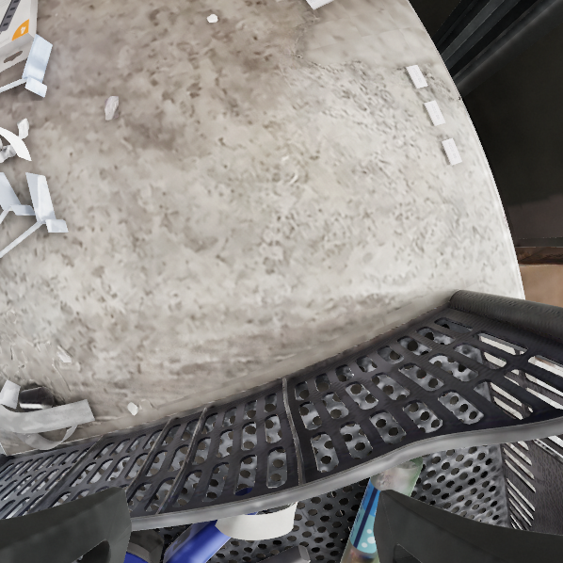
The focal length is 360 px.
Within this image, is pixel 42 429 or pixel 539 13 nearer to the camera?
pixel 42 429

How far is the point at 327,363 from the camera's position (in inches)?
10.68

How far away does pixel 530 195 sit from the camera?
80.8 cm

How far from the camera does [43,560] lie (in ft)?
0.119

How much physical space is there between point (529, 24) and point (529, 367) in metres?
0.475

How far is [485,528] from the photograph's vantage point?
0.042m

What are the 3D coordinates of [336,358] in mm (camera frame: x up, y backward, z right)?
(-58, -271, 42)

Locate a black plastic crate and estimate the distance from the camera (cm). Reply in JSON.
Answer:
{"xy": [495, 426], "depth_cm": 11.9}

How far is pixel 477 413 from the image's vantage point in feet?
0.906

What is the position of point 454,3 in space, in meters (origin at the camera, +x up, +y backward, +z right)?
(0.734, -0.698, 0.482)

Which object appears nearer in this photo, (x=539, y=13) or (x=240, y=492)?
(x=240, y=492)

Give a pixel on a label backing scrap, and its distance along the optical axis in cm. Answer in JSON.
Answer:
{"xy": [31, 418], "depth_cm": 24.5}

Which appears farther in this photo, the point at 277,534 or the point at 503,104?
the point at 503,104

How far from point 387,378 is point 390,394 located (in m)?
0.015

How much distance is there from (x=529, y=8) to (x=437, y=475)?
540 millimetres

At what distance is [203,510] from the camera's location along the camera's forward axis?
129 millimetres

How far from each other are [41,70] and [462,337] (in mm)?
399

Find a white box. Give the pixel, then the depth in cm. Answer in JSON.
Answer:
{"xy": [19, 10], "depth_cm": 21.9}

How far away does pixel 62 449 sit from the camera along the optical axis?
26.6 cm

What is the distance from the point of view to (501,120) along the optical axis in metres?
0.791
